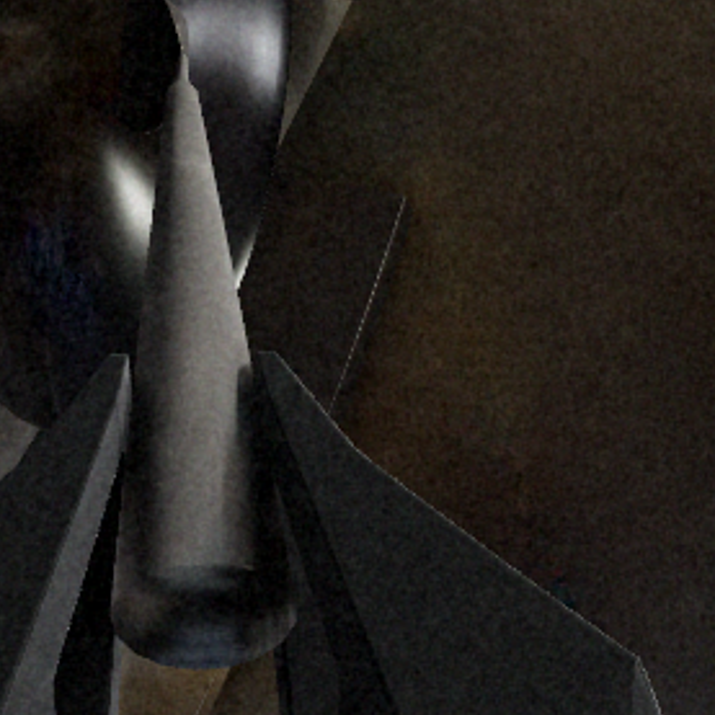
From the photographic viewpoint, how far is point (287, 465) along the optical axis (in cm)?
8.1

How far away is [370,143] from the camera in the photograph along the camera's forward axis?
1059mm

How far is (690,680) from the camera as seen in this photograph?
2.169 ft

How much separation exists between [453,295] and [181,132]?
0.71 metres

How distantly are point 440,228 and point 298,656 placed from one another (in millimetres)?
909

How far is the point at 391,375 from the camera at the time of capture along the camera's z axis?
0.85m

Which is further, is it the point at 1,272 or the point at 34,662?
the point at 1,272

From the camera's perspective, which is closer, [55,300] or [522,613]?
[522,613]

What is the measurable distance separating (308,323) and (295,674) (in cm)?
68.1

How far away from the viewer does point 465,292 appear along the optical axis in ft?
3.00

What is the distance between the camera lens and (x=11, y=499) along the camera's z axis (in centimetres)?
6.4

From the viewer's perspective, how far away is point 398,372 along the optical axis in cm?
85.5

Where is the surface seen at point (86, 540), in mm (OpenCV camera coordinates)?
(-27, 20, 70)

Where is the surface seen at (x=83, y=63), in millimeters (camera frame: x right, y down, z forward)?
(-207, -223, 494)

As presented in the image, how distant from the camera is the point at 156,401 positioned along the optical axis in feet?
0.31

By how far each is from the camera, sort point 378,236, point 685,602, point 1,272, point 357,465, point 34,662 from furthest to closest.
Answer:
point 378,236 → point 685,602 → point 1,272 → point 357,465 → point 34,662

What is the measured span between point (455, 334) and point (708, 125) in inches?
23.89
